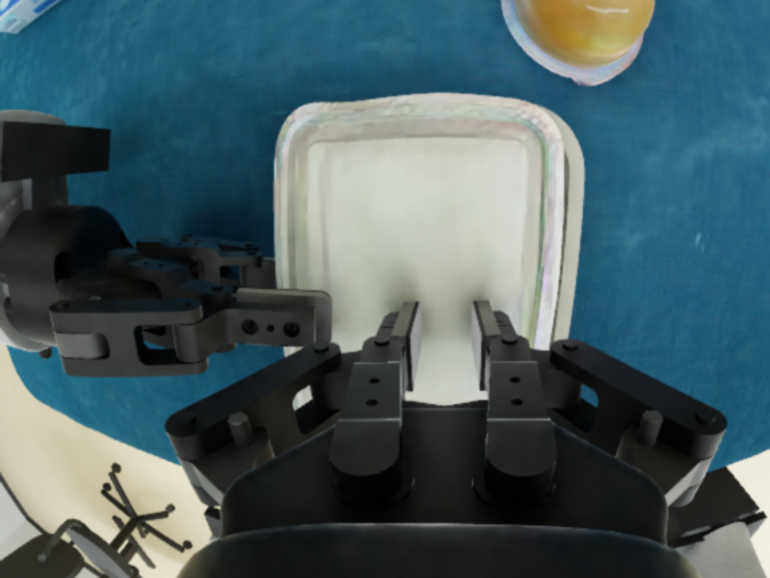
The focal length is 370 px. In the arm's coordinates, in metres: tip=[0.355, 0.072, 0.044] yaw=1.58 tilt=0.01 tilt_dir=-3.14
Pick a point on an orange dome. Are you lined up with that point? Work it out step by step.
Orange dome: pixel (606, 8)
Spot straight below the gripper: (446, 321)
Gap right in the picture ≈ 0.076 m
Gap up in the picture ≈ 0.139 m
Picture right, in the arm's axes = (cos(yaw), sin(yaw)) = (cos(1.58), sin(1.58)) = (-0.009, 1.000)
Picture up, in the arm's axes = (-sin(yaw), cos(yaw)) = (-1.000, -0.009)
Move = gap right × picture right + gap up × picture up = 0.076 × (-0.009, 1.000) + 0.139 × (-1.000, -0.009) = (-0.140, 0.075) m
Goal = tip + move = (0.355, 0.072) + (-0.140, 0.075) = (0.215, 0.147) m
Distance to move = √((-0.140)² + 0.075²) = 0.159 m
Lined up (within 0.02 m)? 0.159 ≥ 0.02, so no
